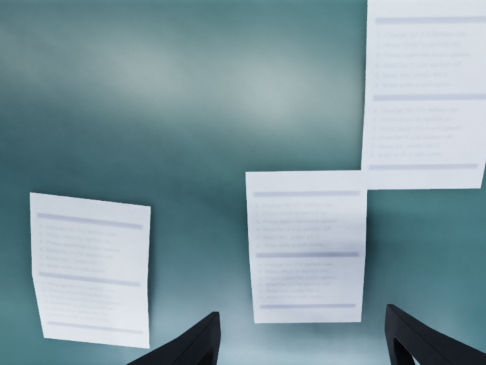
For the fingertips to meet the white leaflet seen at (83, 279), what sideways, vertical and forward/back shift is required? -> 0.110m to the left; 0.005m up; 0.025m forward.
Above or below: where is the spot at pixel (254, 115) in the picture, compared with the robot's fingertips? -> Above.
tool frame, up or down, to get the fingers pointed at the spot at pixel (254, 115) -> Up.
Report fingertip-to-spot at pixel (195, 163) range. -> 0.087m.
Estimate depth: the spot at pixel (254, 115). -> 0.167m.
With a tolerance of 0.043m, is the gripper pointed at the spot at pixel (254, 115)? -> No.
